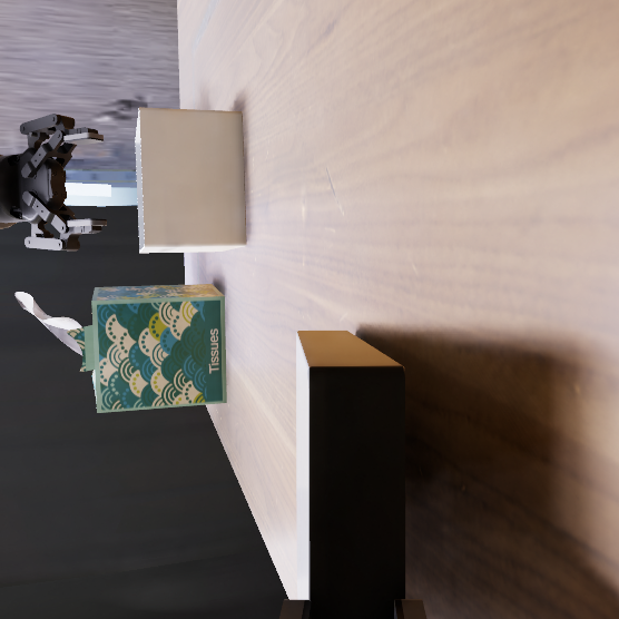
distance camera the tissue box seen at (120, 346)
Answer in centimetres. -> Somewhere near 73.6 cm.
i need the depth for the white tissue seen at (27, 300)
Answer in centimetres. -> It's 75.7 cm away.
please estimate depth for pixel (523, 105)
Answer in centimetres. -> Looks like 18.7 cm.
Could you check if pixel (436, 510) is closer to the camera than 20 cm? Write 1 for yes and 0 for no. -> 0
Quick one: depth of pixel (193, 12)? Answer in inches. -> Pixel (193, 12) sits about 37.1 in away.
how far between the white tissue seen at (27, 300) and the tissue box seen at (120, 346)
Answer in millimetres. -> Estimated: 110 mm.
